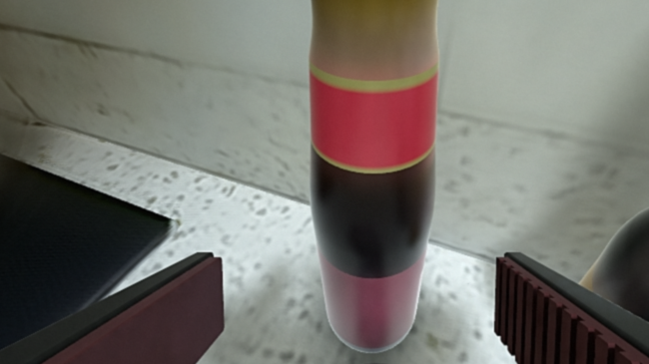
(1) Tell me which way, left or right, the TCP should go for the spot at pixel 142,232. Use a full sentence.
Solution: To bring the tool in line with the spot at pixel 142,232, nudge it left.
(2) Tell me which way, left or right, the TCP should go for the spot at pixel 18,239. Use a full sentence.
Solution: To bring the tool in line with the spot at pixel 18,239, nudge it left.
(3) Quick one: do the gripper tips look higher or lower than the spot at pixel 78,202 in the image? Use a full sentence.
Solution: The gripper tips are lower in the image.
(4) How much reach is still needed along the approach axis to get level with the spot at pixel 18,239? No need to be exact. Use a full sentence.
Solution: Moving straight along its axis, the tool tip reaches the level of the spot at pixel 18,239 after 0.13 metres.
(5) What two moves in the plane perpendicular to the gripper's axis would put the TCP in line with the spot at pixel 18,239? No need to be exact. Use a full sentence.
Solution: The sideways and vertical offset from the gripper's axis to the spot at pixel 18,239 is 0.25 metres to the left and 0.02 metres down.
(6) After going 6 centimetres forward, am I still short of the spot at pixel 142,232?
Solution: yes
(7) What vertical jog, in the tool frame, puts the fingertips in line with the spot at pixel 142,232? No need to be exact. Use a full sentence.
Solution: The gripper's vertical error to the spot at pixel 142,232, expressed in its own frame, is 0.02 metres down.
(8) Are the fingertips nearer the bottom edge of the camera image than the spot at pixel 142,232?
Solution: Yes.
